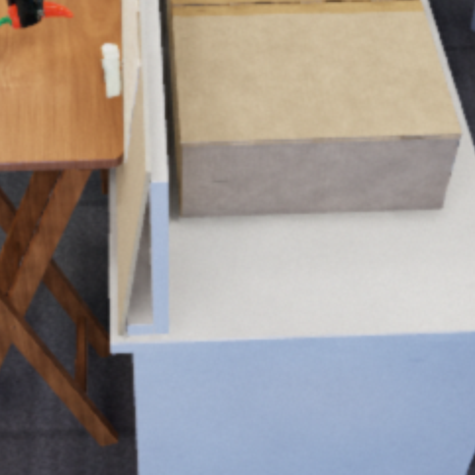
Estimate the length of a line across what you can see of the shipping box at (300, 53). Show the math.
True size ~ 33.3 cm
Edge pixels: (170, 57), (437, 49)
Size in pixels = sqrt((437 - 170)**2 + (57 - 49)**2) = 267 px
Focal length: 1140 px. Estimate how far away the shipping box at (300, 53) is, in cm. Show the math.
Distance = focal length * true size / size in pixels = 1140 * 33.3 / 267 = 142.2 cm
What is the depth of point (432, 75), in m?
1.387
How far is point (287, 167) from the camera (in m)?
1.348
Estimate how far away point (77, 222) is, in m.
2.172
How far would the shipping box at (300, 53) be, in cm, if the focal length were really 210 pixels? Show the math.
Distance = focal length * true size / size in pixels = 210 * 33.3 / 267 = 26.2 cm
